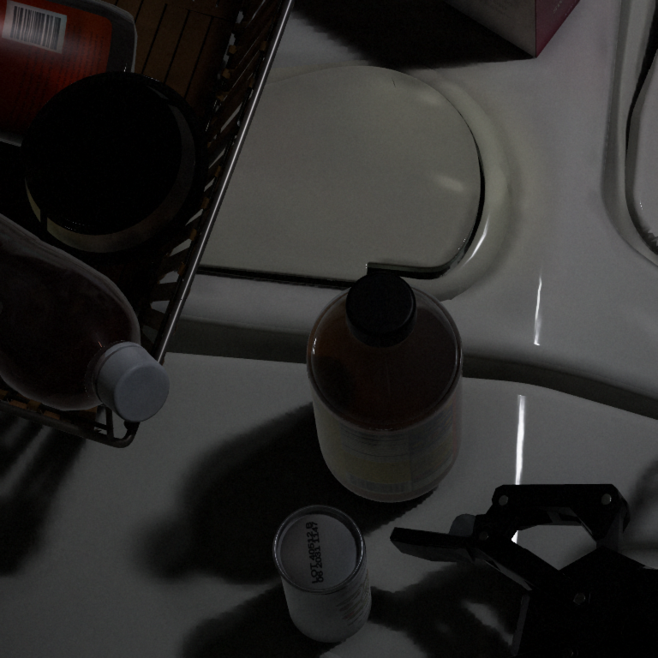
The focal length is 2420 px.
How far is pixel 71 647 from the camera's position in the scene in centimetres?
116.6

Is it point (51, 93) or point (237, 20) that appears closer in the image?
point (51, 93)

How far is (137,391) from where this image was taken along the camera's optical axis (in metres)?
1.076

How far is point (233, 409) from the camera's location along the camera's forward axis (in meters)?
1.204

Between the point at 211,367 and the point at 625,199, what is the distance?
23.6cm

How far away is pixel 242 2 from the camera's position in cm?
126.6

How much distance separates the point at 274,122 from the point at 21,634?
29.1cm

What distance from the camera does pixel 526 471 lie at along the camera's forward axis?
1187 millimetres

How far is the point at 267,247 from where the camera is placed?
1.222m

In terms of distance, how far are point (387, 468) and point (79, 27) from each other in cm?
27.0

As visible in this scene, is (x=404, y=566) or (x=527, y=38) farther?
(x=527, y=38)

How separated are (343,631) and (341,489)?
0.076m

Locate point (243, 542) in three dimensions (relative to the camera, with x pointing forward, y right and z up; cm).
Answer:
(118.1, -4.2, -10.4)

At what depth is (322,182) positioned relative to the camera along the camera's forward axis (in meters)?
1.230

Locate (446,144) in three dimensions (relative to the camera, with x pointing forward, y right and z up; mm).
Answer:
(1238, 60, 95)

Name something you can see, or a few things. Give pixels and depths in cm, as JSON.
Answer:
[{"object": "small white can", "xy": [320, 559], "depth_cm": 108.8}, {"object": "dark round container", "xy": [149, 144], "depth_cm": 119.7}]

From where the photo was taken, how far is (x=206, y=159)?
115.6 centimetres

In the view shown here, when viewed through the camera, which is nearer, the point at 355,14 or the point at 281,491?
the point at 281,491
